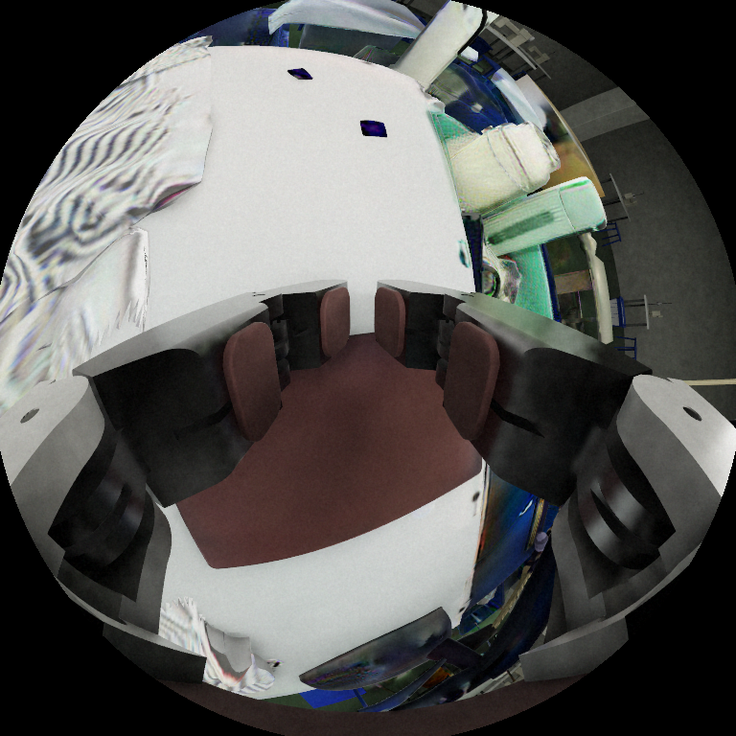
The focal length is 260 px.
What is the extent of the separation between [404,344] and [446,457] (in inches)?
5.14

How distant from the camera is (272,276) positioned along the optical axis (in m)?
0.14

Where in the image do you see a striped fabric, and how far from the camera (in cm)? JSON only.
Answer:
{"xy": [126, 269], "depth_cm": 9.7}

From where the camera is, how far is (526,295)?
40.3cm

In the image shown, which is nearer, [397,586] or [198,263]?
[198,263]

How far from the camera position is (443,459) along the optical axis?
0.643 feet

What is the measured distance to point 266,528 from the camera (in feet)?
0.45

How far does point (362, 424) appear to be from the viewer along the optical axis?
0.535 ft

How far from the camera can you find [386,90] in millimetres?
167

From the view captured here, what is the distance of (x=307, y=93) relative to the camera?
13.3cm

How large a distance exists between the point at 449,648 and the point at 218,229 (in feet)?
1.53

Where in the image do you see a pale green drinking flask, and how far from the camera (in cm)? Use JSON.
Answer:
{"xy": [525, 227], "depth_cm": 29.4}

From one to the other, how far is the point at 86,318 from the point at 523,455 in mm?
211

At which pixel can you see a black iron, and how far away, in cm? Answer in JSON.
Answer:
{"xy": [395, 648], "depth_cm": 17.1}

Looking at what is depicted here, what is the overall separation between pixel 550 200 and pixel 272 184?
0.34 meters

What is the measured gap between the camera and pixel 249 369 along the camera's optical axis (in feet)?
0.19

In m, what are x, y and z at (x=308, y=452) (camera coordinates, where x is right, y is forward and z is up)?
(-0.036, 0.148, -0.051)

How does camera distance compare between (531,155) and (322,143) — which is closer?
(322,143)

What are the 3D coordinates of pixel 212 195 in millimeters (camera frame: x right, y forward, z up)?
(-98, 117, 109)

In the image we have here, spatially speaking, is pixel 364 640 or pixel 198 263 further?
pixel 364 640
